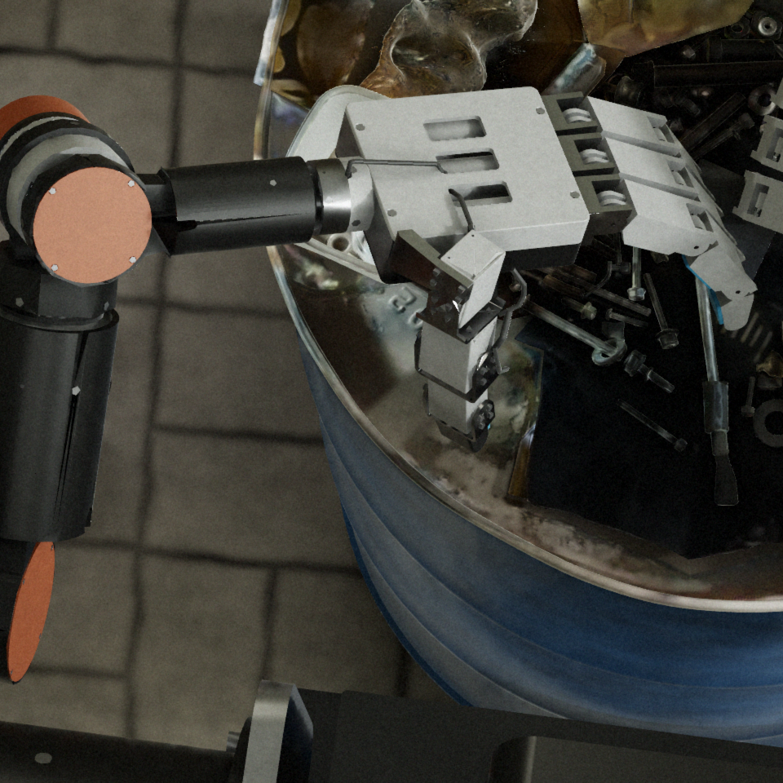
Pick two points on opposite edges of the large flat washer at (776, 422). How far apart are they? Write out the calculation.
True size ~ 2.9 cm
Endpoints: (776, 399), (776, 446)
Size in the image = 446 - 399 = 47 px
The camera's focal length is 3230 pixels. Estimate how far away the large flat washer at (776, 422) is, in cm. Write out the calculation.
Distance = focal length * true size / size in the image = 3230 * 2.9 / 47 = 199.3 cm
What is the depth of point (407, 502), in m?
2.048
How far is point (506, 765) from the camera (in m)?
1.253
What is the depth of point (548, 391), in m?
1.909
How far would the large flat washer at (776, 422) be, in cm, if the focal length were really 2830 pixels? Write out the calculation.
Distance = focal length * true size / size in the image = 2830 * 2.9 / 47 = 174.6 cm
